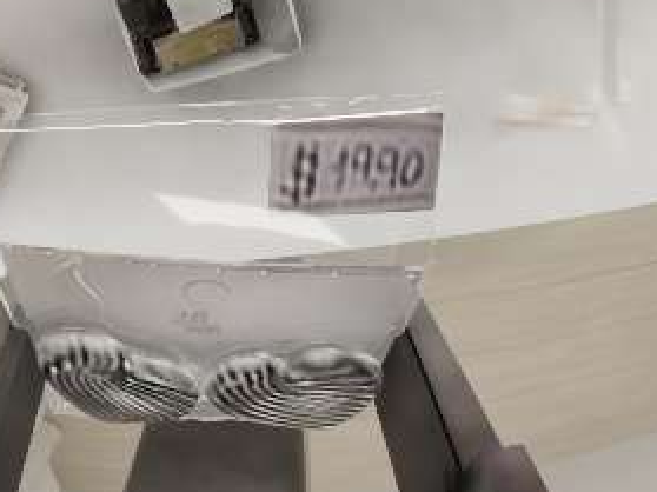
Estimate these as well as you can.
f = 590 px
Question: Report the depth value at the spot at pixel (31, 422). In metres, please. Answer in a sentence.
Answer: The distance between the lens and the spot at pixel (31, 422) is 0.080 m.

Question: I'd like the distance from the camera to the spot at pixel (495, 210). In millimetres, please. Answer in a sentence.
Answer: The depth of the spot at pixel (495, 210) is 237 mm.

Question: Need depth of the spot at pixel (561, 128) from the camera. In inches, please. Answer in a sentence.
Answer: Relative to the camera, the spot at pixel (561, 128) sits at a depth of 8.8 in.

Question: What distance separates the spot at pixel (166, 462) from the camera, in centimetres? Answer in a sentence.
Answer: The spot at pixel (166, 462) sits 44.0 cm from the camera.

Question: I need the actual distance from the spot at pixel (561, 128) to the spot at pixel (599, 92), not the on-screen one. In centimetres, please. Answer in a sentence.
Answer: The 3D distance between the spot at pixel (561, 128) and the spot at pixel (599, 92) comes to 2.2 cm.

